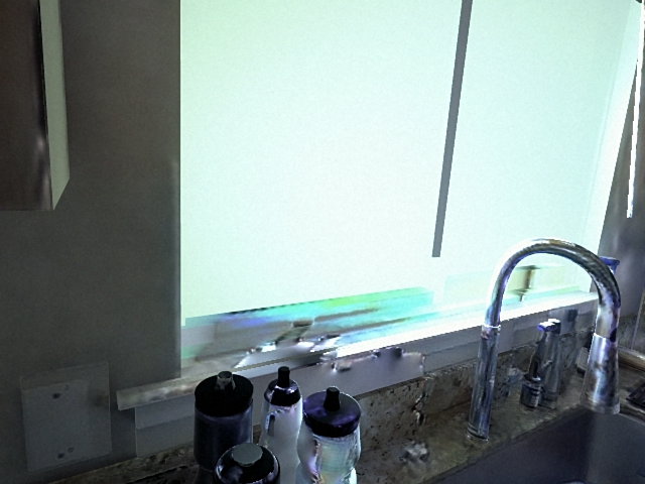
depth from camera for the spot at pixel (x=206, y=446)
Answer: 44.9 centimetres.
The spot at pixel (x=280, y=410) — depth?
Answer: 50.5 centimetres.
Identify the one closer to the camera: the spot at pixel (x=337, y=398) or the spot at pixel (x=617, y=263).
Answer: The spot at pixel (x=337, y=398).
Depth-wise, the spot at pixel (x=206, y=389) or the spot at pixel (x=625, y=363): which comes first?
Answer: The spot at pixel (x=206, y=389).
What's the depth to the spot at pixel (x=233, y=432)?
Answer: 44.9 centimetres.
